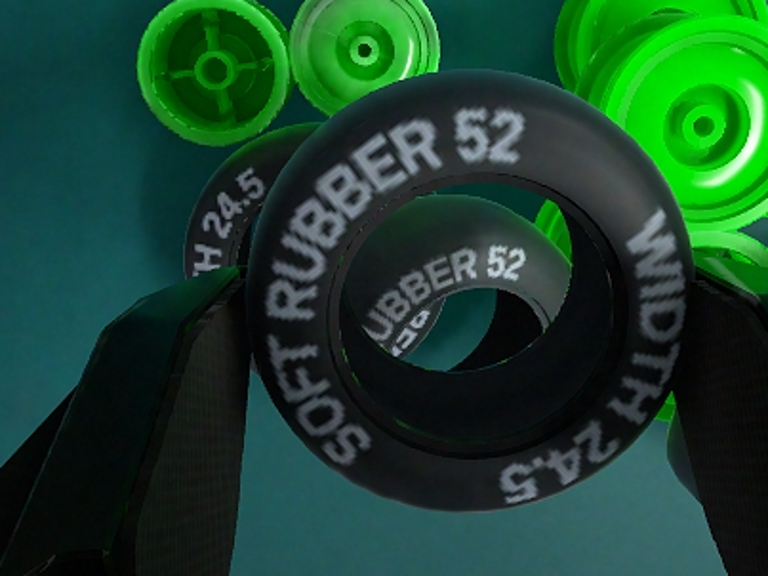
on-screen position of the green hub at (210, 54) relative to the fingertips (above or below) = above
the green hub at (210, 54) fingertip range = 0.07 m
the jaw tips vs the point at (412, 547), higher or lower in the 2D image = higher
